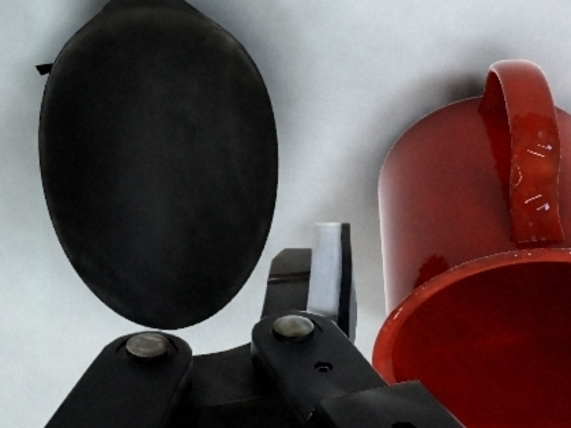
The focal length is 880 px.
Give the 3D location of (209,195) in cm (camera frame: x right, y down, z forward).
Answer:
(-2.6, -0.6, 30.0)

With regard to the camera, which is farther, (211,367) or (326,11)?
(326,11)

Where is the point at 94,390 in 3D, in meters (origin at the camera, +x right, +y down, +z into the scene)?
(-0.023, 0.021, 0.106)

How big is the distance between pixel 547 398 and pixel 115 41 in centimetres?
17.8

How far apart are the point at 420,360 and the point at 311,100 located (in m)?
0.093

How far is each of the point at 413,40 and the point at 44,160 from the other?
0.394 ft

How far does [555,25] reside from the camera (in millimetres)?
269

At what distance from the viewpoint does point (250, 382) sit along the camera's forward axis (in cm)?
11.6

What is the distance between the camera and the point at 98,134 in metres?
0.288

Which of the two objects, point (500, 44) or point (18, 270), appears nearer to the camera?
point (500, 44)

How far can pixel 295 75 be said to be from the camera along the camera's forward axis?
28.6 cm

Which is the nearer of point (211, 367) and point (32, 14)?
point (211, 367)

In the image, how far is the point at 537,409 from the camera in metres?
0.284

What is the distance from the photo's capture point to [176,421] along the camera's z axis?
0.111 m

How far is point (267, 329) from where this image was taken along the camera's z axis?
11.9cm

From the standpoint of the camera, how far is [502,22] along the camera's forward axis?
10.60 inches

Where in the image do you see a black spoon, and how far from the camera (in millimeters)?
(164, 180), 301 millimeters

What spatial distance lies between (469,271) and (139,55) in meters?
0.125
